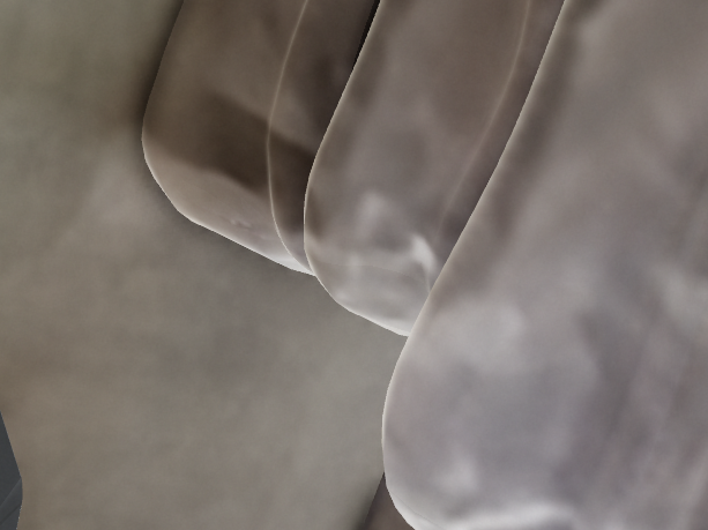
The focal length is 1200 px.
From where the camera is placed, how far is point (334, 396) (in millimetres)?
245

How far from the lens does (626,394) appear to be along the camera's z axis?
0.332 ft

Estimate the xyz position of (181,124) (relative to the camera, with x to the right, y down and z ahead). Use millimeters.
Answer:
(-25, -21, 179)

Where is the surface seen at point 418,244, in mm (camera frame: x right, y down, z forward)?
(8, -2, 144)

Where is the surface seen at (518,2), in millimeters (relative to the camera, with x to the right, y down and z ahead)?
(19, -31, 140)

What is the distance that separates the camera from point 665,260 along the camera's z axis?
0.101 m

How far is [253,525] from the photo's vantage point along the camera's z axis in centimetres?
23.9

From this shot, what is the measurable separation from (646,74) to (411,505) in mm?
46

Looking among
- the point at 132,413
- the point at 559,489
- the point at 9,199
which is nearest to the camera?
the point at 559,489

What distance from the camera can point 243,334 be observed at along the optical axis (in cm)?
21.8

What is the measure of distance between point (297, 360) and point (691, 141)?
0.138m

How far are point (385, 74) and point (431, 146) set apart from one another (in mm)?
13

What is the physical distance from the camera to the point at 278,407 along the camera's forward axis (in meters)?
0.233

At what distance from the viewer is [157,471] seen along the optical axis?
21.3cm

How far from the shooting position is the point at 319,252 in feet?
0.509

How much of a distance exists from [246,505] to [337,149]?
103 mm

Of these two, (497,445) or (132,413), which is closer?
(497,445)

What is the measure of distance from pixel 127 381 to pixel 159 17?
6.0cm

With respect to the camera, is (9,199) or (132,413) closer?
(9,199)

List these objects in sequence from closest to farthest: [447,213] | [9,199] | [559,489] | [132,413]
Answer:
[559,489] < [447,213] < [9,199] < [132,413]

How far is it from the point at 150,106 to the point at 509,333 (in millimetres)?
92

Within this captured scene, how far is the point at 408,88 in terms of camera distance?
0.148m
